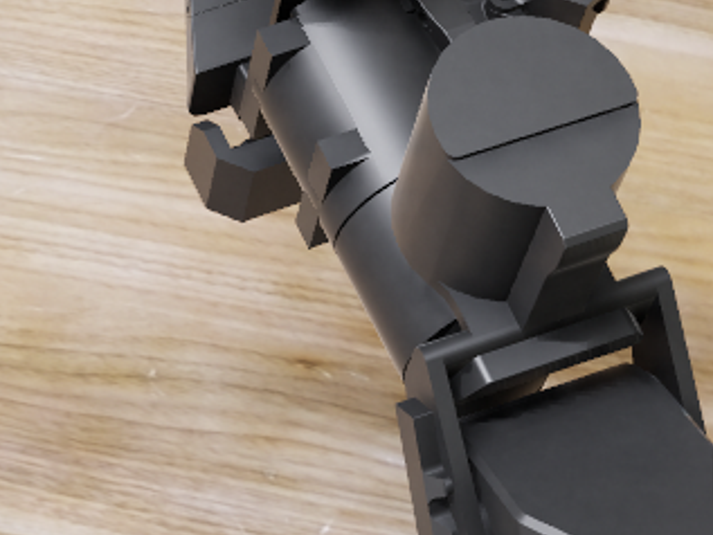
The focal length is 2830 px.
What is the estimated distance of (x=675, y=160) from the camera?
1206 mm

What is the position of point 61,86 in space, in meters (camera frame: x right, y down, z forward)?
(-0.123, -0.076, 1.180)

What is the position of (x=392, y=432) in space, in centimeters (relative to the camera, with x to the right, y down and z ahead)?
(1.4, 6.5, 112.5)

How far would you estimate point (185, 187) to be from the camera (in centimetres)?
116.5

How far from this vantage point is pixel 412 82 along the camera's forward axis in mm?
827

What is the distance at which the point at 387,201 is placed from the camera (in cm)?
81.3

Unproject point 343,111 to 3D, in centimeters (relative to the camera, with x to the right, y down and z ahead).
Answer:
(-0.4, -4.5, 82.4)

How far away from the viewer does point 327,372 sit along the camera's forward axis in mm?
1134

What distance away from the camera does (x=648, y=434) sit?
2.553ft

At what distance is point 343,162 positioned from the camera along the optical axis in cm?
81.5

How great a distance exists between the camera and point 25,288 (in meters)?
1.13

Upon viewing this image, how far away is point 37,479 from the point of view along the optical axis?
3.586 ft
